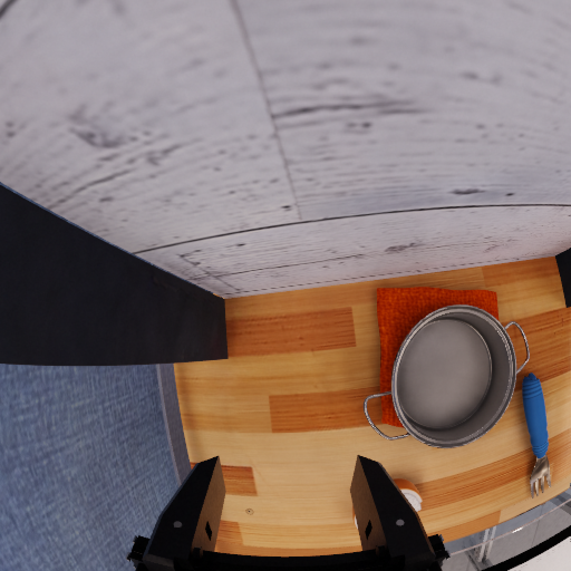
From where this photo was taken, how far away is the spot at <436, 360>, in mm? Digits only.
193

Range to the silver metal pot at <457, 344>, in mm? Digits only.
192

What's the distance to the fork at <529, 384> from the camera position, in mm? Digits only.
166

Tell me how far it is between the silver metal pot at <457, 344> and the spot at <483, 386>. [mm] Digits only.
46

What distance separates the fork at <529, 384> from the spot at <9, 417>, in mm? Digits only.
355

